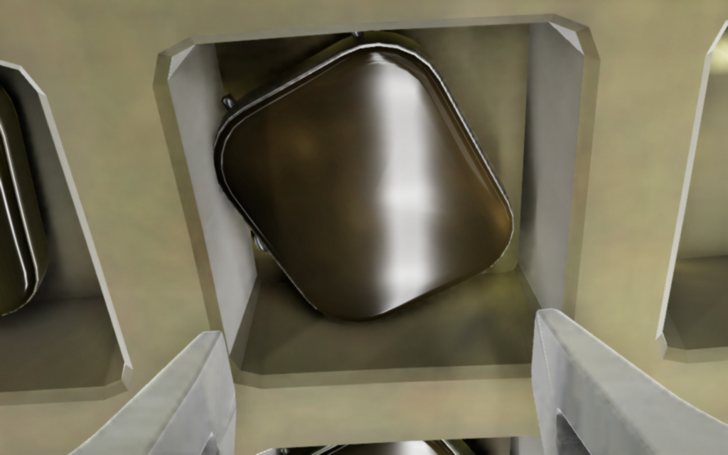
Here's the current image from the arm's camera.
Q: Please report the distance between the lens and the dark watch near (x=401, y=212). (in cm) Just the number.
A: 13.4
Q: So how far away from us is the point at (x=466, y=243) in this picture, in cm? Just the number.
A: 13.8
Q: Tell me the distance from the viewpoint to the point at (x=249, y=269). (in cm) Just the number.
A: 15.3
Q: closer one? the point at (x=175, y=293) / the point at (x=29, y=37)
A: point at (x=29, y=37)
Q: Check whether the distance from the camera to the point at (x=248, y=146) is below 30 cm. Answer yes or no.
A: yes
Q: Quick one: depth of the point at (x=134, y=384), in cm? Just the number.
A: 13.9
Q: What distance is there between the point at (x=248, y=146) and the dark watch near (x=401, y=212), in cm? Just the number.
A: 2.8
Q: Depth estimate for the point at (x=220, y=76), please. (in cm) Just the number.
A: 13.6
